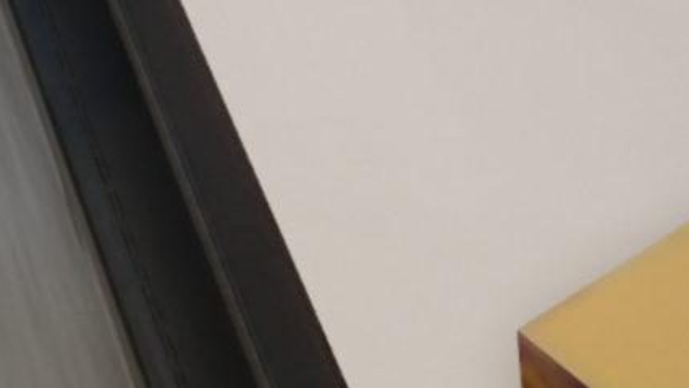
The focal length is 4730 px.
Tell me the distance from the viewpoint to the thick wooden block near (x=639, y=341). Answer in cm.

about 67.5 centimetres

How far away does the spot at (x=256, y=104) sit from the point where this was shot? Answer in cm.

about 73.4 centimetres

What's the camera depth reading for the spot at (x=634, y=138)? Answer in cm.

about 72.3 centimetres

